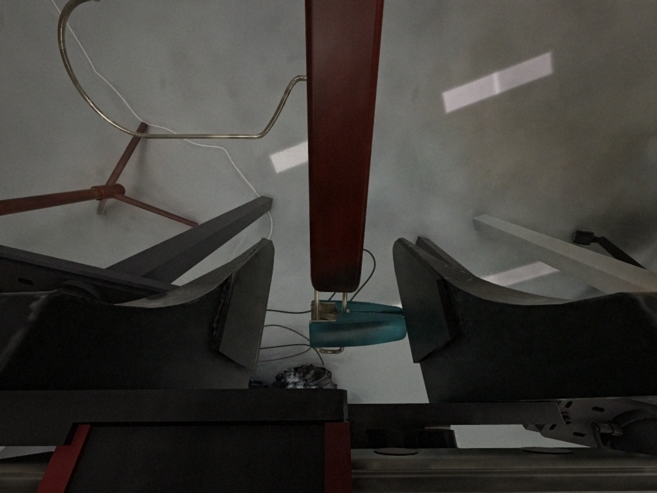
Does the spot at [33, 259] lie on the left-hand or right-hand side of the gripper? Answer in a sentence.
From the hand's current position, the spot at [33, 259] is to the left.
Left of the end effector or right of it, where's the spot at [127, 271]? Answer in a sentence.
Relative to my fingers, the spot at [127, 271] is on my left.
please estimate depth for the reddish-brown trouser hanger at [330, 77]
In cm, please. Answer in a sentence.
From where the picture was taken, the reddish-brown trouser hanger is about 10.0 centimeters away.
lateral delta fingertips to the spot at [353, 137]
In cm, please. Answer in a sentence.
Relative to the jaws, the side-to-side position of the spot at [353, 137] is 0.9 centimeters to the right.
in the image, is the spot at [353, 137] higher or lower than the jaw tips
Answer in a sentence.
The spot at [353, 137] is higher in the image.
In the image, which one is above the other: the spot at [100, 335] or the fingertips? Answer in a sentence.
In the image, the fingertips are above the spot at [100, 335].
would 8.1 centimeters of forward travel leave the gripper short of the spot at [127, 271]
No
